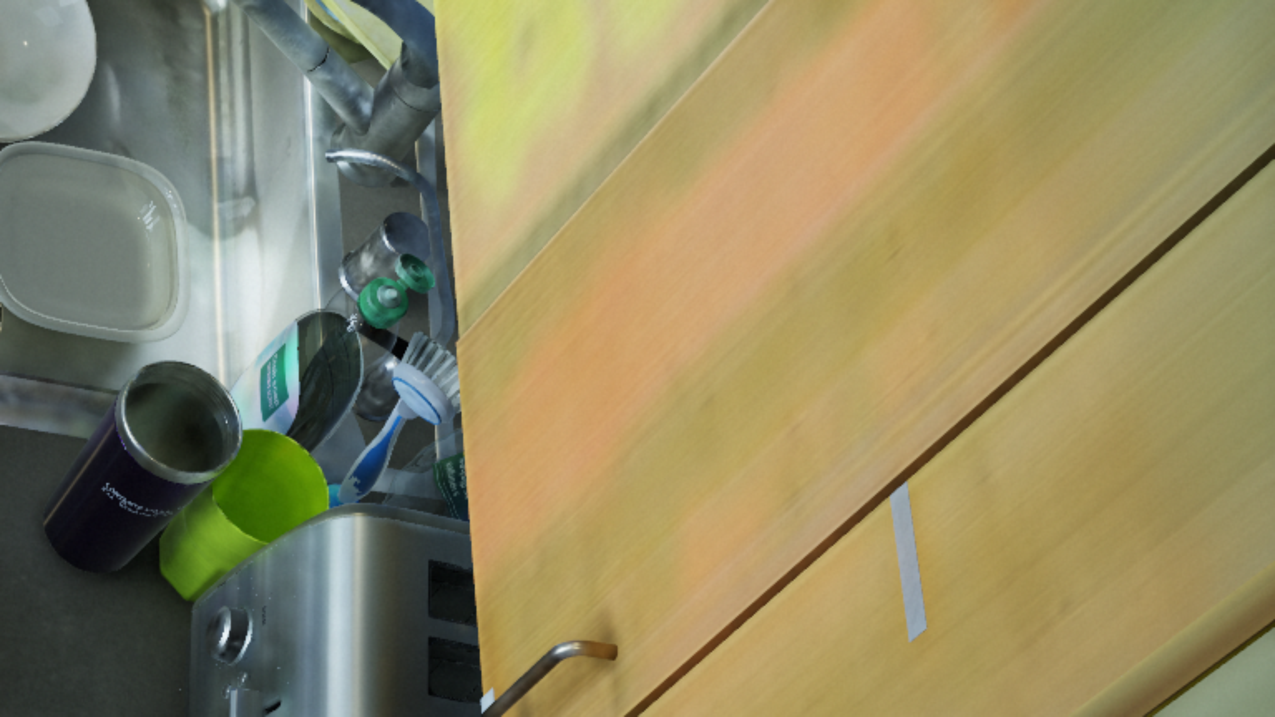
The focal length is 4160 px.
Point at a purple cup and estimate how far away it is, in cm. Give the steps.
Position in the image: (146, 465)
Endpoints: (98, 426), (182, 510)
Apparent size = √((182 − 98)² + (510 − 426)²) = 119 px
True size ≈ 7.7 cm
Distance from the camera = focal length × true size / apparent size = 4160 × 7.7 / 119 = 269.2 cm
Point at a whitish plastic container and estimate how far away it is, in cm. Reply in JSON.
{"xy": [107, 276], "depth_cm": 298.7}
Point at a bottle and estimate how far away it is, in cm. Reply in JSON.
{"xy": [324, 374], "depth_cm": 270.9}
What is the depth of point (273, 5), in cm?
286.0
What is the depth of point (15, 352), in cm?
294.8
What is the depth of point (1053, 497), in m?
1.79
